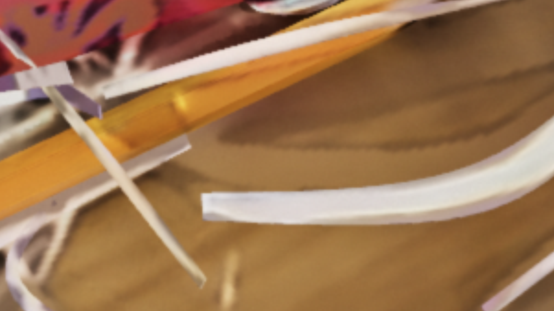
Q1. How far does the bent white strip at (405, 197) lie from the point of view of this shot?
A1. Roughly 7.1 in.

Q2. Please determine how far apart the bent white strip at (405, 197) and the point at (529, 159) are.
A2. Looks like 0.7 in.

Q3. From the camera's point of view, is the point at (173, 127) more than 10 in away?
A3. Nope.

Q4. what depth is the point at (184, 256) at
A4. Close to 6.3 in.

Q5. How far from the camera would you say the point at (529, 159) is?
A5. Depth: 7.3 in.

Q6. How far is the point at (402, 8) from me, looking through this camera?
A6. Roughly 7.3 in.

Q7. The point at (172, 105) — depth?
A7. Estimated at 6.9 in.

Q8. Need depth of the point at (240, 65) from the camera.
A8. Approximately 7.1 in.

